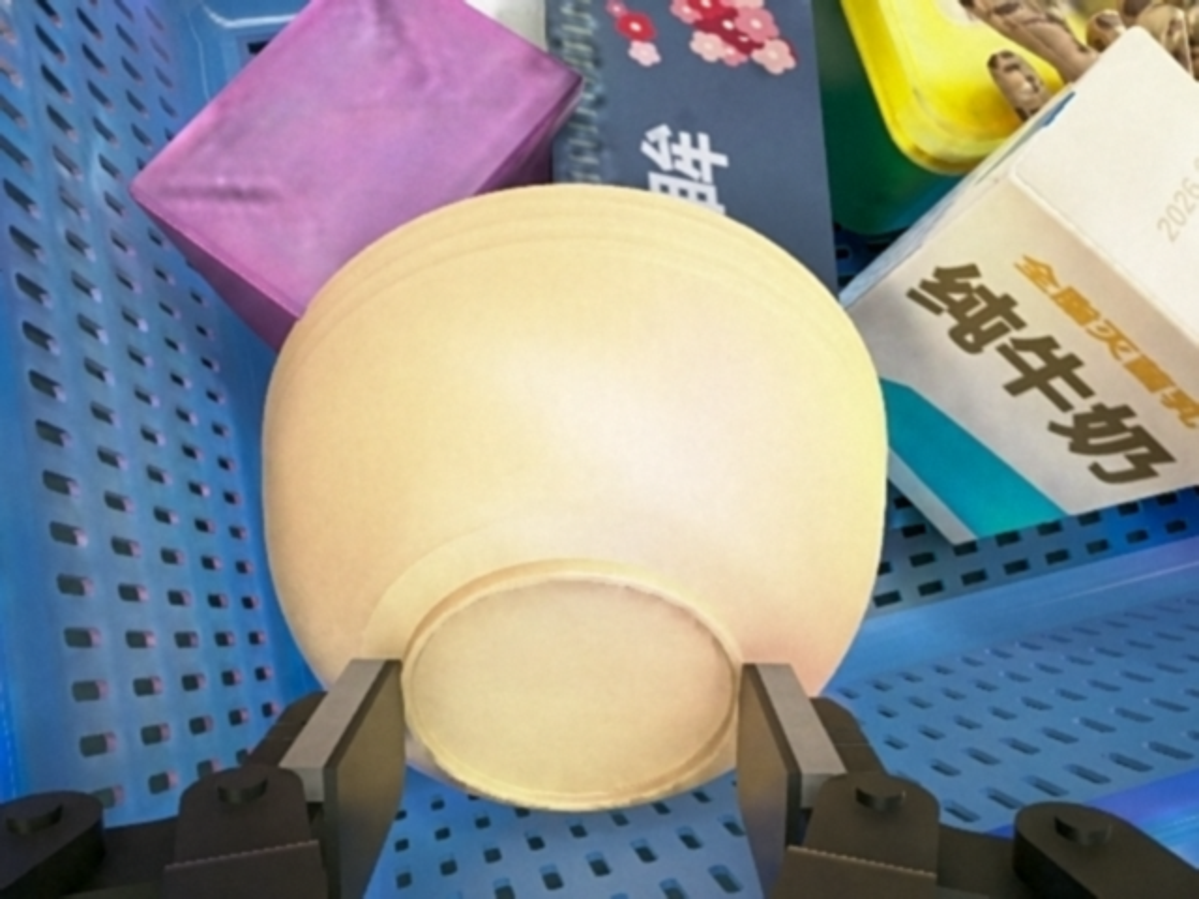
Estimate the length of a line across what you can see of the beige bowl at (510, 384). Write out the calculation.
Real size ≈ 10.0 cm
Edge pixels: (575, 183), (575, 810)
Size in the image = 810 − 183 = 627 px
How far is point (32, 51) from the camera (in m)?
0.166
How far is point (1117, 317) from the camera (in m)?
0.159
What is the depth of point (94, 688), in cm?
21.8
